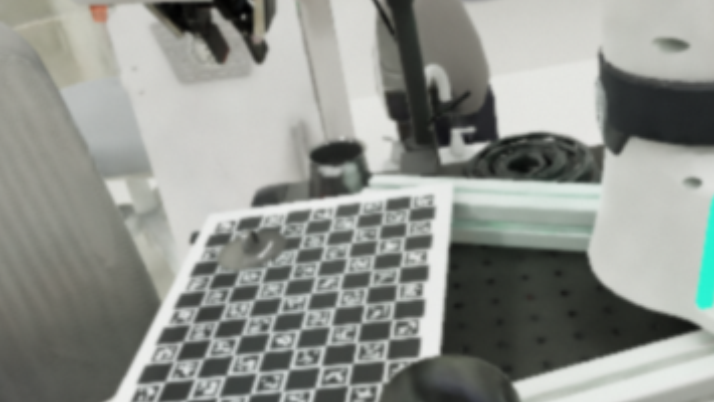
1. Tell me the distance between the camera and the checkered calibration board at [298, 348]. I need it in cm.
58.0 cm
2. How far apart, point to point, are the point at [65, 214] and the checkered calibration board at [298, 348]? I need it in cm.
38.4 cm
3. Need depth of the small pot lid at [242, 260] from the camera. I need it in cm.
68.7 cm
4. I want the one farther from the camera, the point at [252, 79] or the point at [65, 214].
the point at [252, 79]
5. Is the point at [399, 147] nearer to the camera than the point at [294, 109], or the other way round?
the point at [294, 109]
